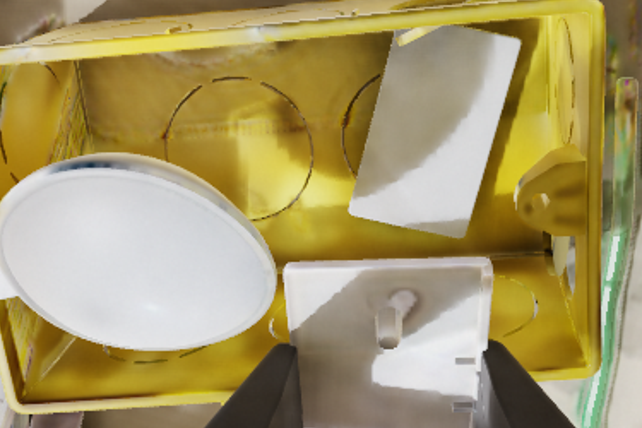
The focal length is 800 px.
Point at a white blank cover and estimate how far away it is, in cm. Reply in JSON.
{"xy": [444, 153], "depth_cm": 16.2}
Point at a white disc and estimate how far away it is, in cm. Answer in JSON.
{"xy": [139, 262], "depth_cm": 11.3}
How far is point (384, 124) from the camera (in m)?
0.16
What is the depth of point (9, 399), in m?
0.14
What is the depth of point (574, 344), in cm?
14.1
